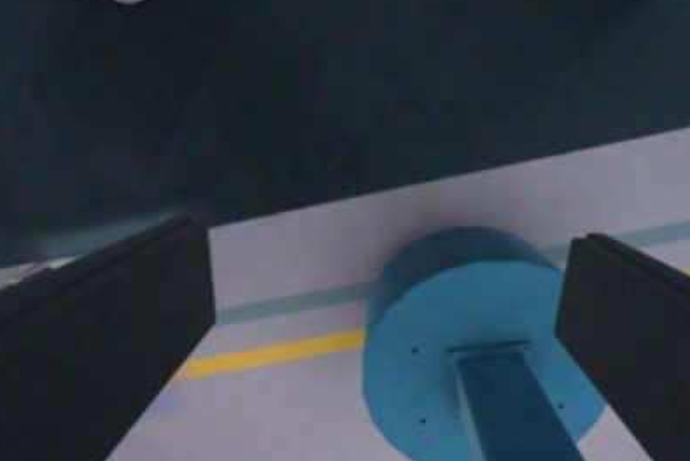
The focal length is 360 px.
right of the claw: the point at (197, 63)? Reply YES or NO. NO
right of the claw: the point at (69, 139)? Reply YES or NO. NO
right of the claw: the point at (281, 46)? Reply YES or NO. NO
depth of the point at (281, 46) roughly 7.1 inches
